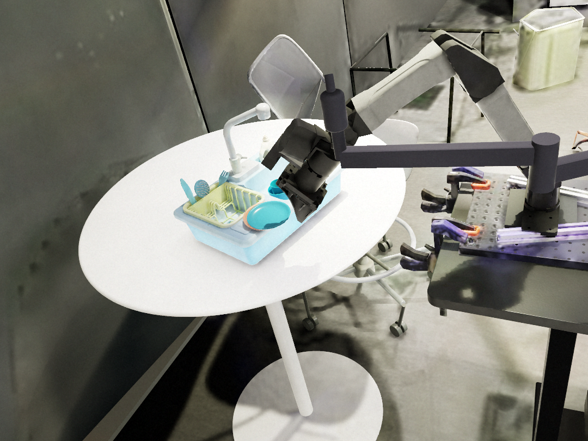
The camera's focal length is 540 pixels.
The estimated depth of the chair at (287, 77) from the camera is 2.1 m.
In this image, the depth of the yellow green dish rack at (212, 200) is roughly 1.4 m.
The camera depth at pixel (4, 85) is 1.7 m.
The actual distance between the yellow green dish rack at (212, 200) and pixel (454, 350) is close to 1.4 m.
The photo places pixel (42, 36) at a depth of 1.8 m.
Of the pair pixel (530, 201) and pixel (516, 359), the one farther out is pixel (516, 359).
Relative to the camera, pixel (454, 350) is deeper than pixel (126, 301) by 1.0 m.
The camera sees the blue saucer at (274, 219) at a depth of 1.2 m.
